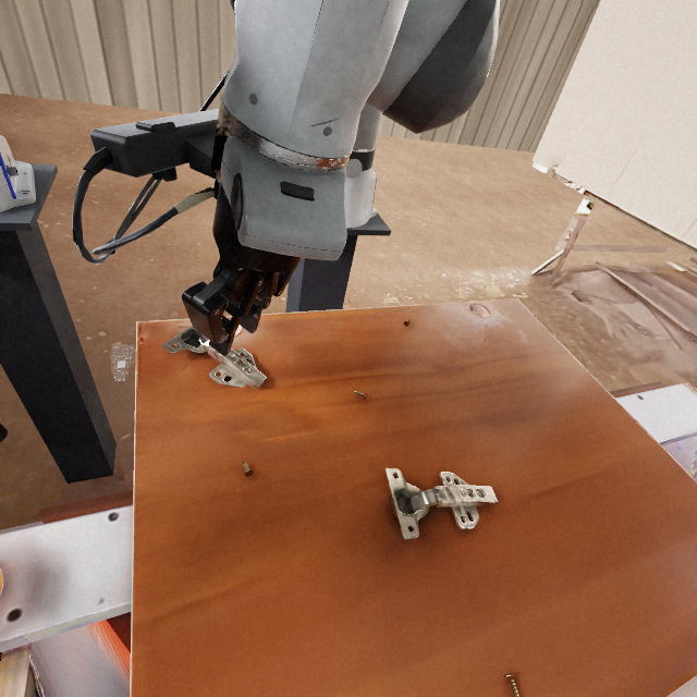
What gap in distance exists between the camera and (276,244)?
0.230 metres

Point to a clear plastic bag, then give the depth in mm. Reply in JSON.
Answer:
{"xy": [122, 369], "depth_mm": 1444}

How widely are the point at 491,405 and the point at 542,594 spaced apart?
0.674ft

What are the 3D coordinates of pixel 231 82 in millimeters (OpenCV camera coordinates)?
(-67, -153, 229)

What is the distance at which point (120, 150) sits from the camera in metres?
0.252

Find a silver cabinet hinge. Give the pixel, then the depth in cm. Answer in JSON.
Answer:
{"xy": [188, 337], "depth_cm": 46.4}

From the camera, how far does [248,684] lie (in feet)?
0.854

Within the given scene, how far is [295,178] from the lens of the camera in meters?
0.242

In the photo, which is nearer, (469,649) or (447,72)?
(447,72)

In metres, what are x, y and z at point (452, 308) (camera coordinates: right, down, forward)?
(0.164, -0.063, 0.629)

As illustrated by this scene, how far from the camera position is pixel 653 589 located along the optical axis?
36.2cm

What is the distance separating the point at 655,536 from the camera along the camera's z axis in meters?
0.403

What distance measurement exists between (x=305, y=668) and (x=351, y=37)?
0.380 meters

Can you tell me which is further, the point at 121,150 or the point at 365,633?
the point at 365,633

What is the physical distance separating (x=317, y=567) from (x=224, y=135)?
12.55 inches

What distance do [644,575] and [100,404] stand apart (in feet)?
3.959

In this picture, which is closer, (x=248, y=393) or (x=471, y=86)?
(x=471, y=86)

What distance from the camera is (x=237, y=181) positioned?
232 mm

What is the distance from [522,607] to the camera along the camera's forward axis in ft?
1.078
